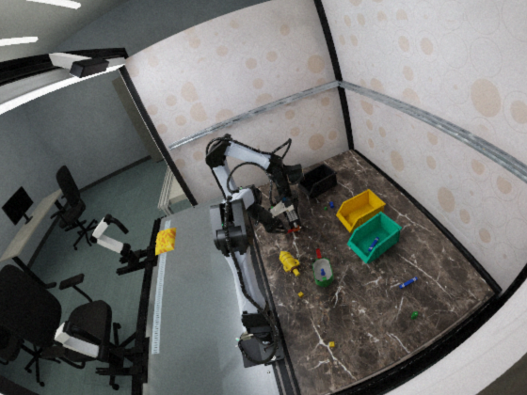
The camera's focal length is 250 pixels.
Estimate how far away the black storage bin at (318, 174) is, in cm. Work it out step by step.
Actual size ~ 19.2 cm
Edge pixels: (302, 190), (335, 171)
Size in pixels = sqrt((335 - 302)**2 + (190 - 171)**2) = 38 px
Depth = focal length * actual size / size in pixels = 250 * 19.2 / 38 = 126.3 cm
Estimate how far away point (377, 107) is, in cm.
101.7
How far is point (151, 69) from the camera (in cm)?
107.5
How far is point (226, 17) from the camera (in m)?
1.016
